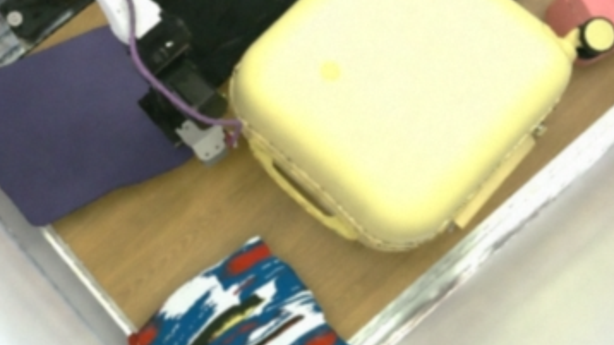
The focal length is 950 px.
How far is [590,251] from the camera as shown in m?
1.073

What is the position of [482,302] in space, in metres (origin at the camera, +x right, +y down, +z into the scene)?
(0.243, 0.181, 1.333)

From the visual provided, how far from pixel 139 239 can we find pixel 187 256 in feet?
0.267

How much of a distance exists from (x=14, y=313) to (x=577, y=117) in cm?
109.2

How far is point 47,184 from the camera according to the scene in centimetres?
147.5

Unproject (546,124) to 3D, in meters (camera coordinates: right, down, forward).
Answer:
(0.398, -0.079, 1.617)

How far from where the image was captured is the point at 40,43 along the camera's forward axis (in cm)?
155.5

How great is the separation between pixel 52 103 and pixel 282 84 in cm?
41.3

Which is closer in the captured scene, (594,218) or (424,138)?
(594,218)

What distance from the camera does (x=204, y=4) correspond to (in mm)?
1578

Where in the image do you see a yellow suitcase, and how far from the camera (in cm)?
(355, 78), 135.0 cm

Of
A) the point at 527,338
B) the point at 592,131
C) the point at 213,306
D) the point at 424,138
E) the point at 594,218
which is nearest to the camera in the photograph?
the point at 527,338

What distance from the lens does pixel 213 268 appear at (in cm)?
146.6

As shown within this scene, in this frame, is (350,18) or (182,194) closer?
(350,18)

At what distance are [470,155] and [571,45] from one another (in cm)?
23.0

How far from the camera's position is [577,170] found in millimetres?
1618

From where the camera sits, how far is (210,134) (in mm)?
1384

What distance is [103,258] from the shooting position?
149.2 cm
